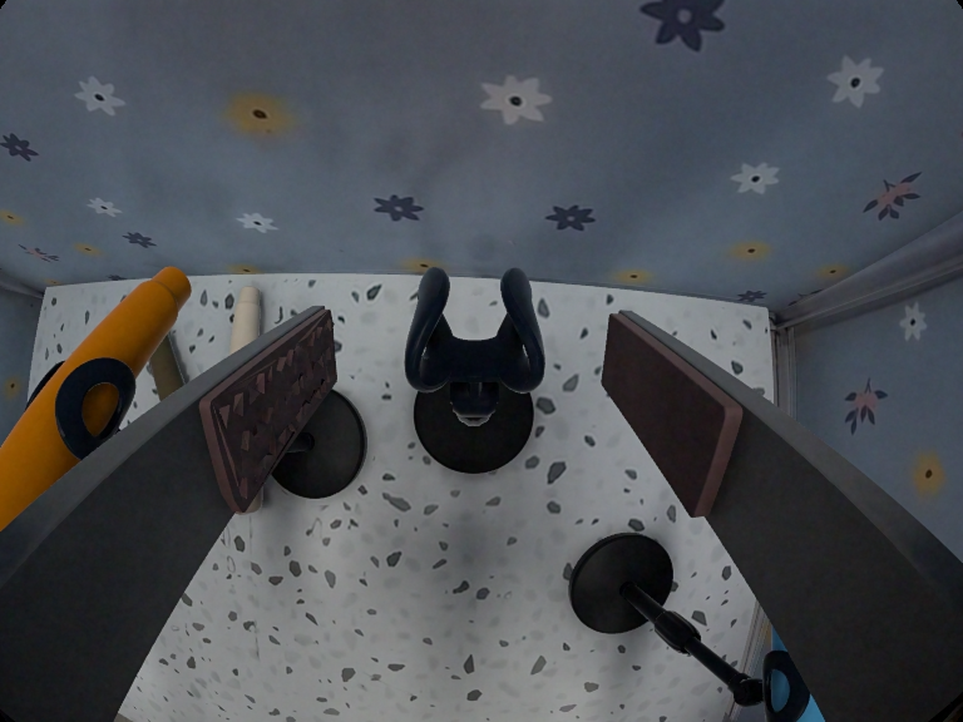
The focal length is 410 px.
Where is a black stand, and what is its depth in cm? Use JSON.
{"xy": [472, 411], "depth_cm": 14.4}
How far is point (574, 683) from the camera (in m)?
0.346
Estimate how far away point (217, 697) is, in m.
0.323
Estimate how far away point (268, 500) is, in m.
0.372
